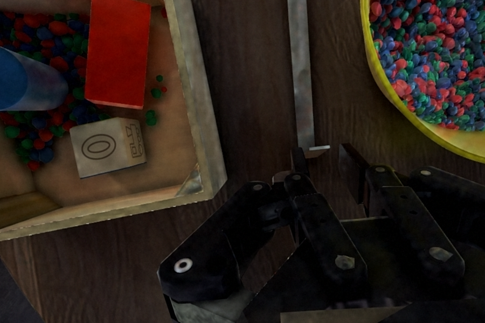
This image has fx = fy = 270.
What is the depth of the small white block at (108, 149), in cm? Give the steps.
Physical span ≈ 3.0 cm
Endpoints: (102, 120), (113, 171)
Apparent span = √((113 − 102)² + (171 − 120)²) = 52 px
Depth = focal length × physical span / apparent span = 270 × 3.0 / 52 = 15.6 cm
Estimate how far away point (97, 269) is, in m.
0.194
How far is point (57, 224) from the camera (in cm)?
13.2
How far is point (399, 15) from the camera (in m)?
0.184
